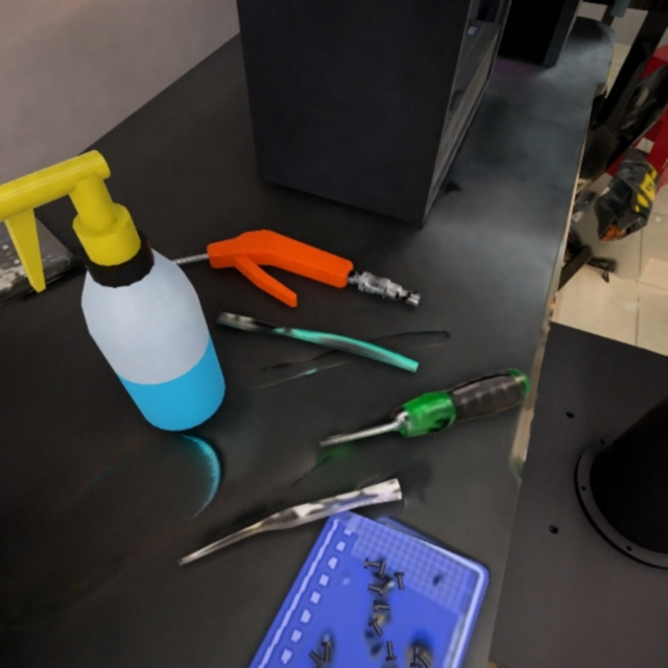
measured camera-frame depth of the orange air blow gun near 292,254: 19.0 inches.
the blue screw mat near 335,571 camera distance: 12.7 inches.
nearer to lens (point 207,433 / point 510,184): Point 207,433.
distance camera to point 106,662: 11.6 inches.
